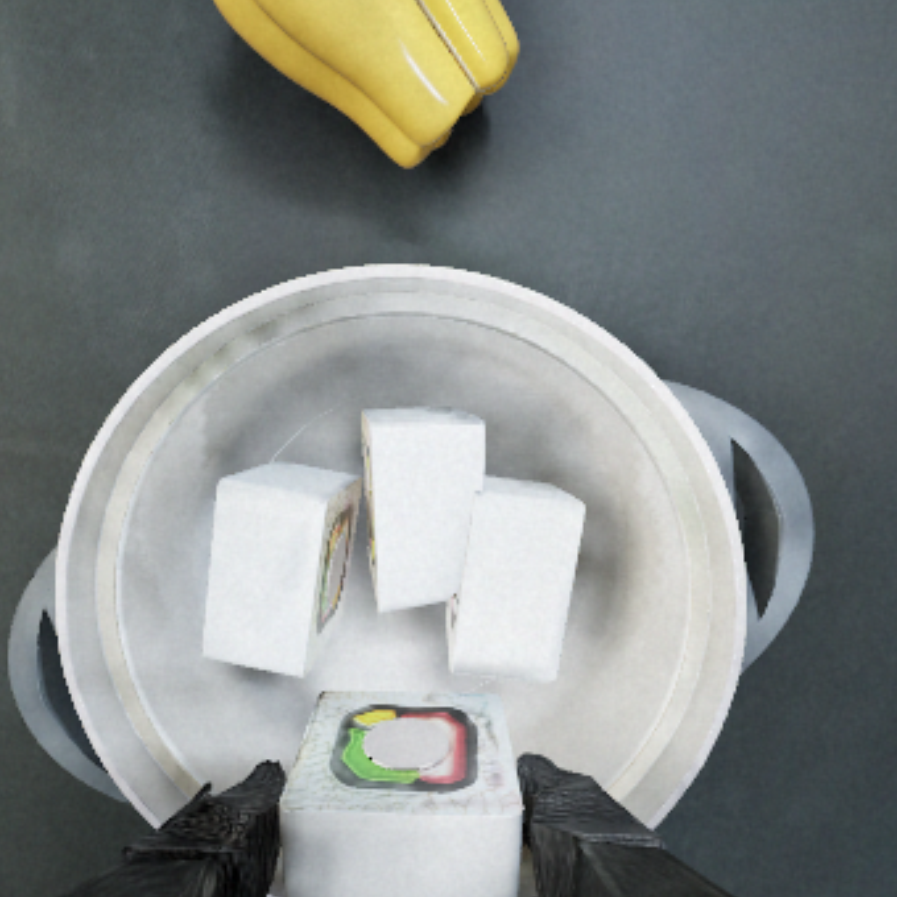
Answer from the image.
the yellow toy bell pepper located at (323, 27) relative to gripper (centimeters; count left and down and forward as positive) = (1.4, -12.8, 4.2)
